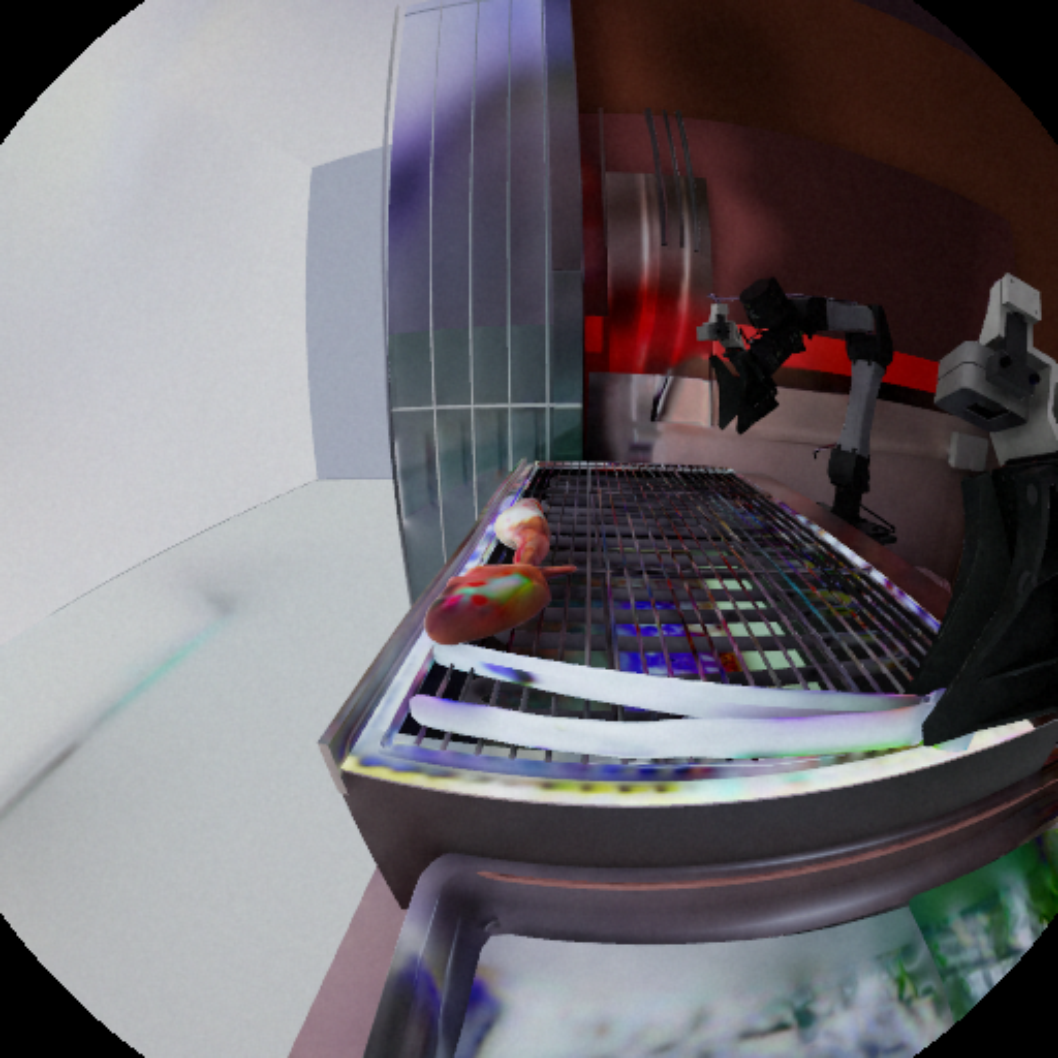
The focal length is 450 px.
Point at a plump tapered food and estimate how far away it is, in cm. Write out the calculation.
Pixel: (494, 587)
Edges: (489, 566), (510, 628)
Apparent size = √((510 − 489)² + (628 − 566)²) = 65 px
True size ≈ 4.4 cm
Depth = focal length × true size ÷ apparent size = 450 × 4.4 ÷ 65 = 30.5 cm
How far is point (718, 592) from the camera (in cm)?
38.7
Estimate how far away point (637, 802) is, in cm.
16.7
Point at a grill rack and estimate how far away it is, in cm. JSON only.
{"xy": [918, 608], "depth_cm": 28.5}
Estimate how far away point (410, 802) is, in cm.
18.6
